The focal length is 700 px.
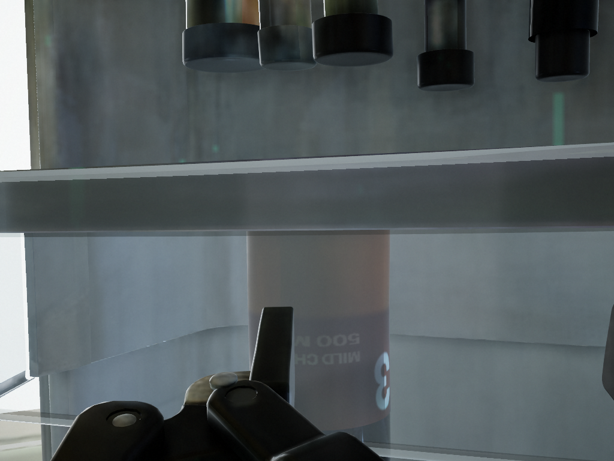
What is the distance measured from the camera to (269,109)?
0.461m

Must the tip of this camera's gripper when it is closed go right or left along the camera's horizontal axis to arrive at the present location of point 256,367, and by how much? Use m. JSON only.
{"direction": "left", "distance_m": 0.042}

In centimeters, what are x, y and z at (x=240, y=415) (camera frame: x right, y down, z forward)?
(-1.0, 2.9, 11.0)

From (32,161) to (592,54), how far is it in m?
0.328

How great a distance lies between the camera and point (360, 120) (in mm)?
436

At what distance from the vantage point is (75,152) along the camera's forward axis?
1.281 feet

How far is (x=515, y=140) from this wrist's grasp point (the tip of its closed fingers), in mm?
256

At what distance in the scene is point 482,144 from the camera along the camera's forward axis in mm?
407

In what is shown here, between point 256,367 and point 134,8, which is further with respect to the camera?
point 134,8

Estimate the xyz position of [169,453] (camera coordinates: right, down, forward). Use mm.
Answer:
(-21, 35, 109)

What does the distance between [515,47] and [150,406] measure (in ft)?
1.127

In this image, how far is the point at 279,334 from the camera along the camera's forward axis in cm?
14.3

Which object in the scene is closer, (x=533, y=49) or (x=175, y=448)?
(x=175, y=448)

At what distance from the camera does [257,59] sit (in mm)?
395

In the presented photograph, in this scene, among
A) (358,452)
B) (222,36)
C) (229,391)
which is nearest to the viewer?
(358,452)

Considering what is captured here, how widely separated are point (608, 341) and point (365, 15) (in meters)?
0.197

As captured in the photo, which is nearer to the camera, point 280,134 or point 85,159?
point 85,159

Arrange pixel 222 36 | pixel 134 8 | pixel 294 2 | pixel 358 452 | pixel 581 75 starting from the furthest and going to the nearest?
pixel 134 8 > pixel 222 36 > pixel 294 2 > pixel 581 75 > pixel 358 452

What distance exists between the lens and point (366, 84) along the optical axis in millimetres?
433

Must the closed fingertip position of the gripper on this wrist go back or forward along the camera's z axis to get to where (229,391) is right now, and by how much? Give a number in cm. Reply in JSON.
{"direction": "back", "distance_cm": 5.2}

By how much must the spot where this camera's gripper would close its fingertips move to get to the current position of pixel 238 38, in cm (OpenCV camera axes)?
(-7.0, -12.9, 21.6)

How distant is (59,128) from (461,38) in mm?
215

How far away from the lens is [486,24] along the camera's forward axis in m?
0.402

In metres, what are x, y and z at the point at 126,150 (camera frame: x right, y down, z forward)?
(-0.110, -0.048, 0.429)

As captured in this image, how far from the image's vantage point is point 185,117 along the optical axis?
1.557 ft

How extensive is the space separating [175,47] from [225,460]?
399 millimetres

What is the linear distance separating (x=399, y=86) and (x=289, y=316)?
0.981ft
